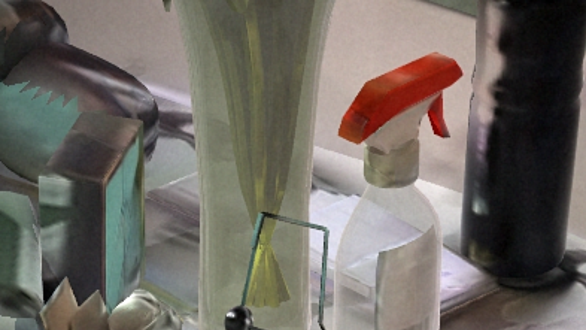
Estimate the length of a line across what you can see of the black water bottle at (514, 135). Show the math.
True span ≈ 7.1 cm
Endpoints: (468, 132), (576, 141)
Span in pixels = √((576 − 468)² + (141 − 132)²) = 108 px
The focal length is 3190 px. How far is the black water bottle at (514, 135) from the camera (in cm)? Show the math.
Depth = focal length × true span ÷ span in pixels = 3190 × 7.1 ÷ 108 = 209.7 cm
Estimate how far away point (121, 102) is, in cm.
215.4
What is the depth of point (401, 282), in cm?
196.5
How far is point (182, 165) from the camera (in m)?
2.231
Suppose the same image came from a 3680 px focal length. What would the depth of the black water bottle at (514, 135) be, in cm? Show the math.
Depth = focal length × true span ÷ span in pixels = 3680 × 7.1 ÷ 108 = 241.9 cm
